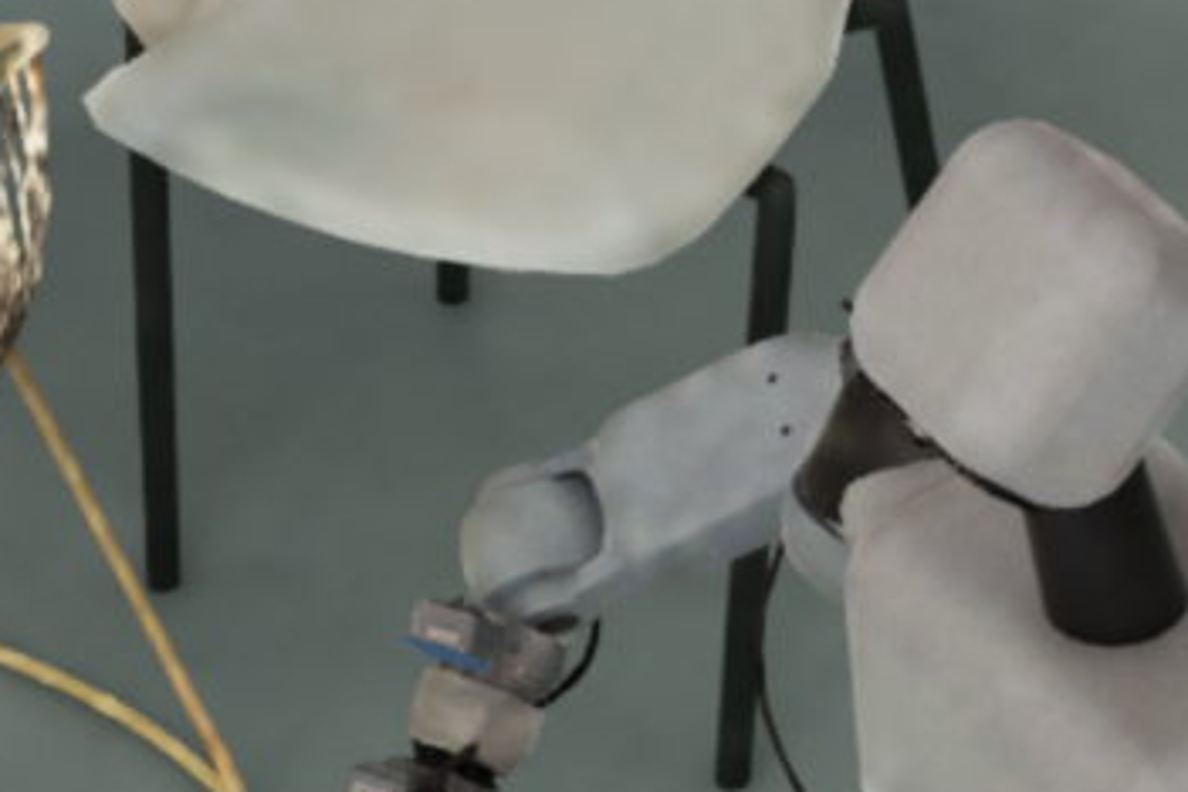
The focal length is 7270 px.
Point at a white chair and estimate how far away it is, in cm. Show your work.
Position in the image: (353, 59)
Opposite edges: (105, 133), (910, 12)
Size in the image = √((910 - 105)² + (133 - 12)²) = 814 px
True size ≈ 52.7 cm
Depth = focal length × true size / size in the image = 7270 × 52.7 / 814 = 470.7 cm
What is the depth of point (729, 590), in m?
4.695
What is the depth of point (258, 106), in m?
4.618
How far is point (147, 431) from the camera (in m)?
4.911
